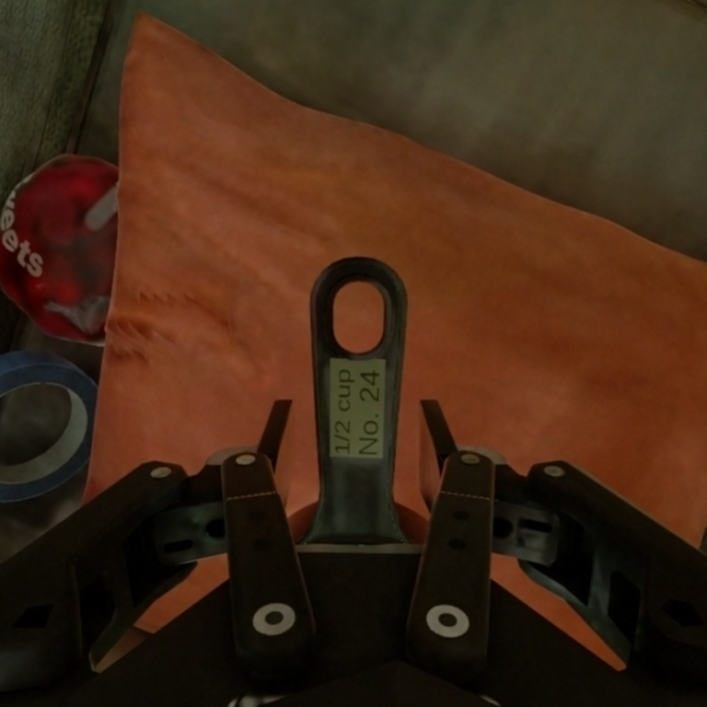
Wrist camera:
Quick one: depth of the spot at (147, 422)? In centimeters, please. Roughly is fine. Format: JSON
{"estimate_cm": 30}
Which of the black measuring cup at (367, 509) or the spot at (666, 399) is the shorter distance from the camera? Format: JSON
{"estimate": "black measuring cup at (367, 509)"}
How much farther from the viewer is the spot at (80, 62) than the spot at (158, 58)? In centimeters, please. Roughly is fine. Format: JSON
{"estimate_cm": 8}
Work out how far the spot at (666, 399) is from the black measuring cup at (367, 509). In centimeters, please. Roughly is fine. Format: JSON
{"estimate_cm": 21}
